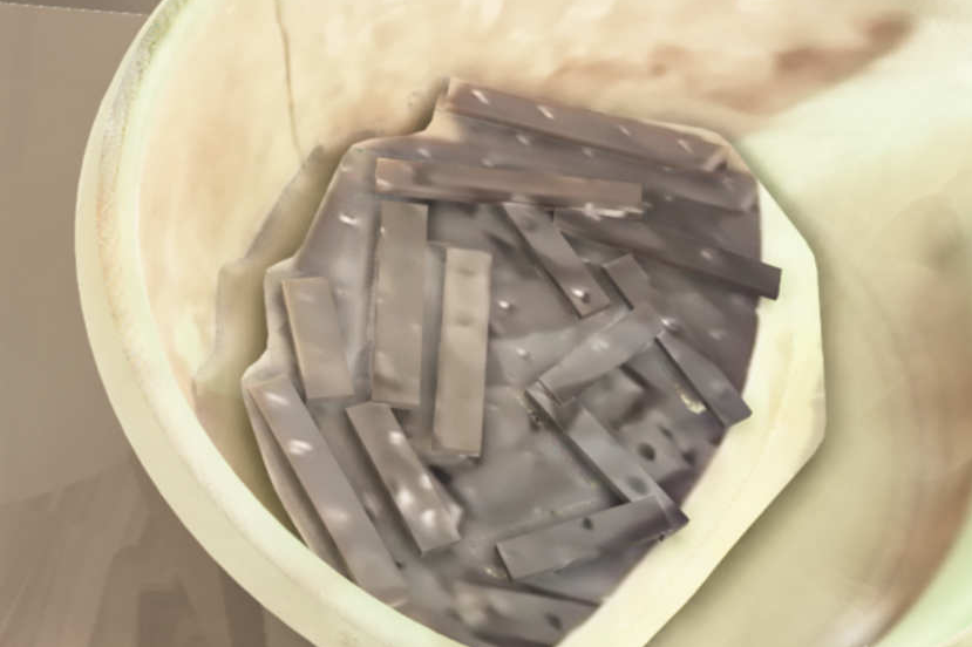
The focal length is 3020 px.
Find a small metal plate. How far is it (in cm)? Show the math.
Position in the image: (631, 481)
Edge pixels: (535, 382), (676, 531)
Apparent size = √((676 - 535)² + (531 - 382)²) = 205 px
Real size ≈ 8.1 cm
Distance = focal length × real size / apparent size = 3020 × 8.1 / 205 = 119.3 cm
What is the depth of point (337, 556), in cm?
111.2
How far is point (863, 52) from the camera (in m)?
1.235
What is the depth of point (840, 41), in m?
1.239
